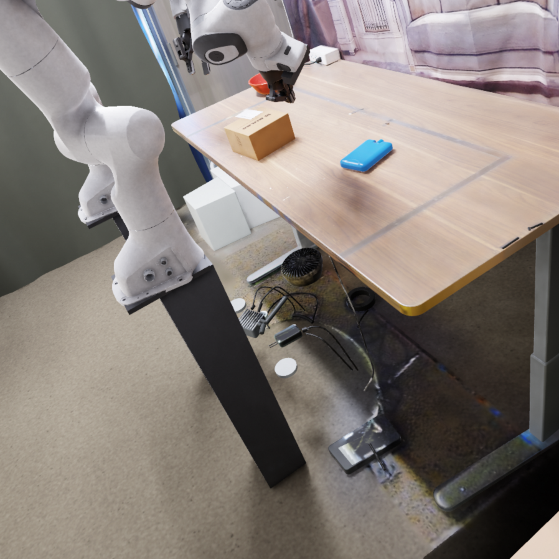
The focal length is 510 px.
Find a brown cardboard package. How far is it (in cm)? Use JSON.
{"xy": [254, 142], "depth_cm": 149.9}
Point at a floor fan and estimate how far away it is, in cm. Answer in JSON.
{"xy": [306, 266], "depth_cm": 236.1}
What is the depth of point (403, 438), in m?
1.66
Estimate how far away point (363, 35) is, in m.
1.88
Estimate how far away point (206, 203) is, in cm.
268.1
